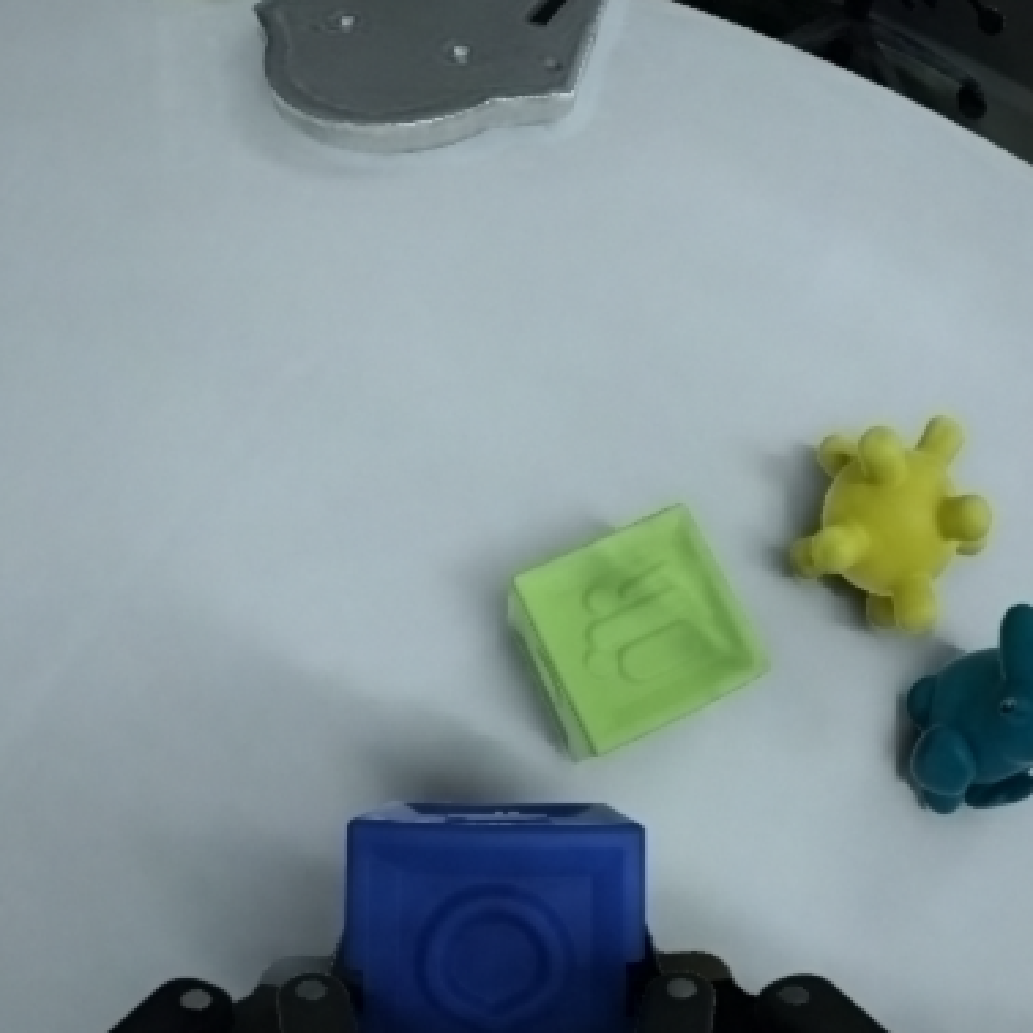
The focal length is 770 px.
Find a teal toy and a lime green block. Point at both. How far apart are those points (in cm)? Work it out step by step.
Teal toy: pixel (966, 728), depth: about 20.3 cm
Lime green block: pixel (654, 624), depth: about 20.0 cm
Offset across the image: about 11.6 cm
Depth offset = 20.3 - 20.0 = 0.3 cm
Total distance = sqrt(offset across the image^2 + depth offset^2) = sqrt(11.6^2 + 0.3^2) = 11.6 cm
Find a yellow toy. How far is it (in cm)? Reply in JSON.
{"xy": [905, 501], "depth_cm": 21.7}
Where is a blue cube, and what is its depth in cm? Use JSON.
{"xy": [446, 922], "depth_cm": 11.6}
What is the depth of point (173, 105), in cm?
36.3
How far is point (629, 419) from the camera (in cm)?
28.5
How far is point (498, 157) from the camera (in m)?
0.341
